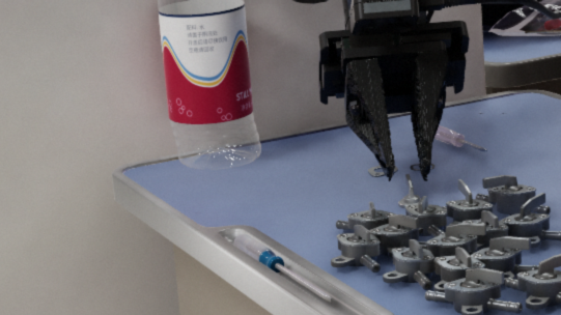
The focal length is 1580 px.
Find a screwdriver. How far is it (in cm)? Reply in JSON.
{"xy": [249, 249], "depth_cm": 97.4}
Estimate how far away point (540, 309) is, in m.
0.853
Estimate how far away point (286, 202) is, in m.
1.080
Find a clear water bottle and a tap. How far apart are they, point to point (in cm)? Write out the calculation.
Clear water bottle: pixel (193, 102), depth ≈ 115.6 cm
Tap: pixel (548, 286), depth ≈ 84.9 cm
Difference across the image ≈ 23.6 cm
Depth difference = 115.6 - 84.9 = 30.7 cm
Distance = sqrt(difference across the image^2 + depth difference^2) = sqrt(23.6^2 + 30.7^2) = 38.7 cm
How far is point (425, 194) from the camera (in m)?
1.071
